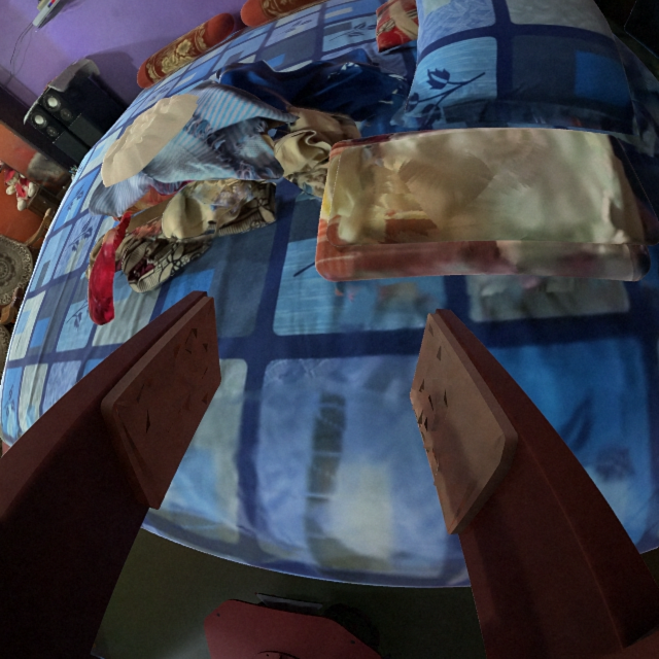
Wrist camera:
* **the striped shirt near column 219, row 137 depth (from camera):** 14.8 inches.
* **the orange bolster pillow near column 178, row 54 camera range:** 38.5 inches.
* **the beige cloth near column 139, row 150 or the folded cloth near column 569, row 194 farther away:** The beige cloth.
* **the surface at column 580, row 165 depth beyond the surface at column 631, row 229:** 1.3 inches.
* **further back: the surface at column 241, row 187 or the surface at column 595, row 142:** The surface at column 241, row 187.
* **farthest of the surface at column 574, row 184 and the surface at column 304, row 122:** The surface at column 304, row 122.
* **the surface at column 159, row 234 depth:** 18.1 inches.
